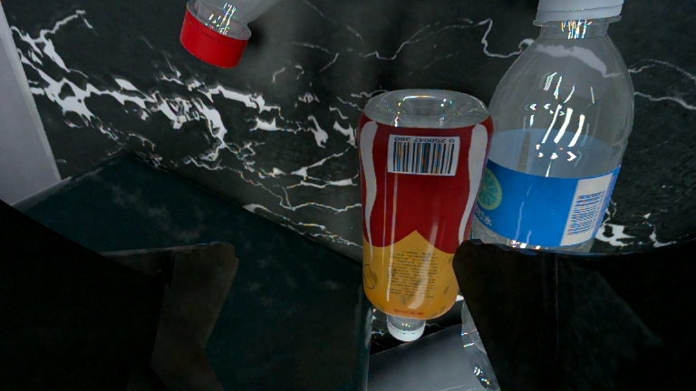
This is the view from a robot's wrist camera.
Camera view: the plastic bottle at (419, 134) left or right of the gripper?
right
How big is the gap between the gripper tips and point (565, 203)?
About 10.9 cm straight-line.
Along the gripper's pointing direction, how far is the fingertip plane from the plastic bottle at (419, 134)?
4.7 cm.
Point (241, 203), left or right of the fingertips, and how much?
Estimate: 8.8 cm left.
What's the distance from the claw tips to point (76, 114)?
26.5 cm away.
